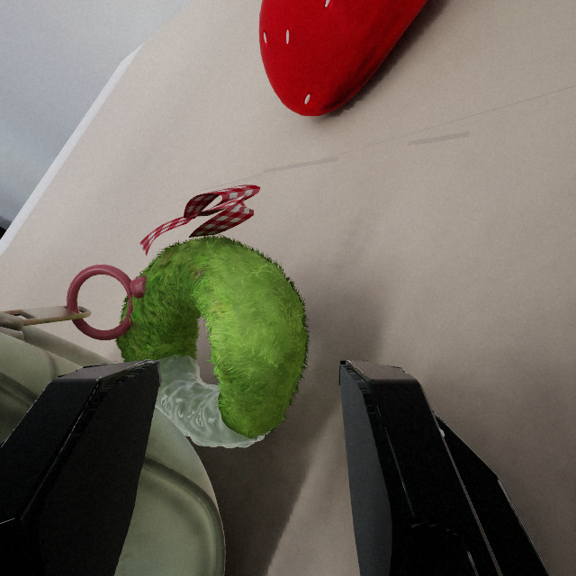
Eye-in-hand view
Measured in 3D, the distance from the spot at pixel (234, 287) to the spot at pixel (31, 214) is 0.64 m.
The spot at pixel (288, 331) is at a depth of 0.11 m.
Seen from the camera, of the spot at pixel (31, 214) and the spot at pixel (331, 170) the further one is the spot at pixel (31, 214).
Looking through the camera, the spot at pixel (234, 287) is about 0.12 m away.
Comparing how far the spot at pixel (514, 492) and the spot at pixel (457, 32) are from the camera, the farther is the spot at pixel (457, 32).
